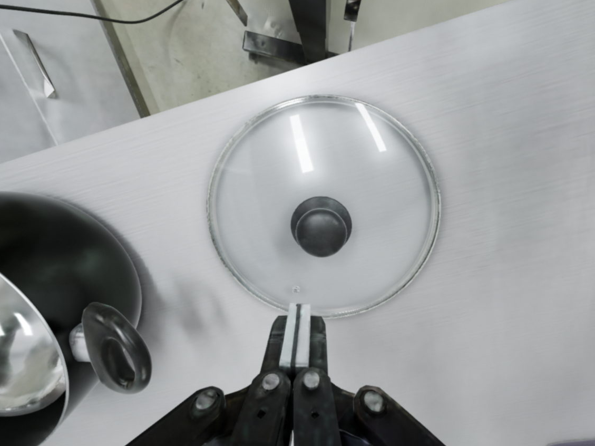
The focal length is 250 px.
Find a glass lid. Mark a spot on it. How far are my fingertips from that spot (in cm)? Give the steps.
Where the fingertips would meet: at (300, 319), depth ~ 12.4 cm
Glass lid: at (334, 167), depth ~ 23.1 cm
Ahead = object depth - fingertip depth = 23.1 - 12.4 = 10.7 cm
Right of the fingertips ~ 2.4 cm
Down from the fingertips ~ -8.9 cm
Distance = sqrt(ahead**2 + right**2 + down**2) = sqrt(10.7**2 + 2.4**2 + (-8.9)**2) = 14.1 cm
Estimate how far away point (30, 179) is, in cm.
26.9
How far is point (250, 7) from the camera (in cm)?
102.0
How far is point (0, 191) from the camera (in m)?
0.240
